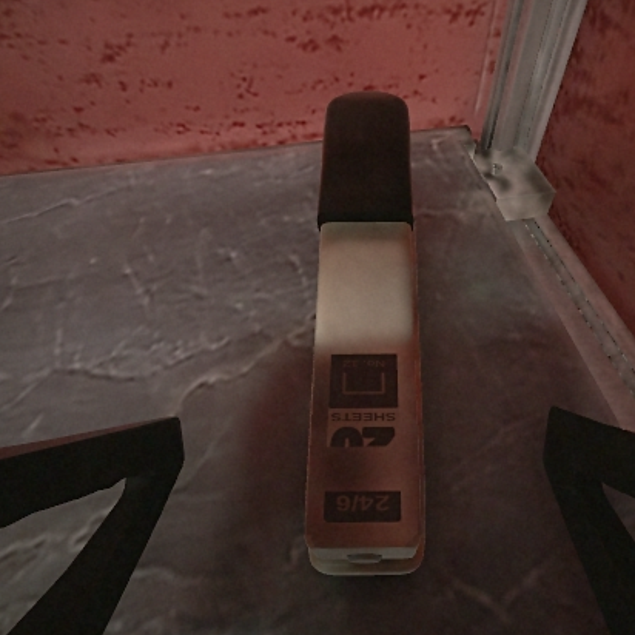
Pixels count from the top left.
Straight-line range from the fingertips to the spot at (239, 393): 5.3 centimetres.
